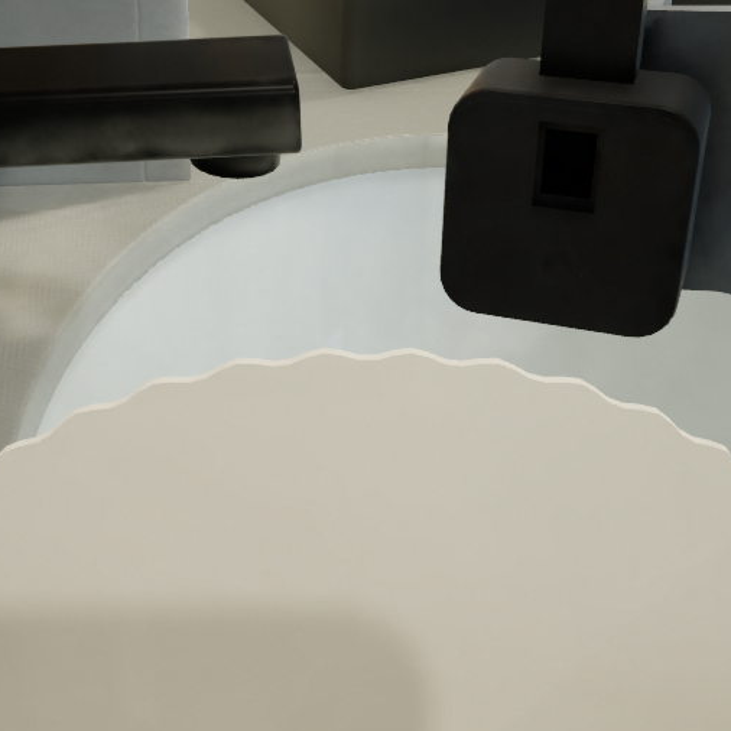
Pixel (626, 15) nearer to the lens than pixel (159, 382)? no
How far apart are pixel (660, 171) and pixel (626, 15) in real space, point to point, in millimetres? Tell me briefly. The distance is about 27 millimeters.
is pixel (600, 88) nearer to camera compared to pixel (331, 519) no
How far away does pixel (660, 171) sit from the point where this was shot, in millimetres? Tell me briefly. Somewhere near 213 millimeters.
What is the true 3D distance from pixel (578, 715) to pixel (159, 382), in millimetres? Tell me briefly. Straight line: 37 millimeters.
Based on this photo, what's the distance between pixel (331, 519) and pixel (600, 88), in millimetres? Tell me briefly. It's about 152 millimeters.
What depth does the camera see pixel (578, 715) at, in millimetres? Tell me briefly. It's about 89 millimeters away.
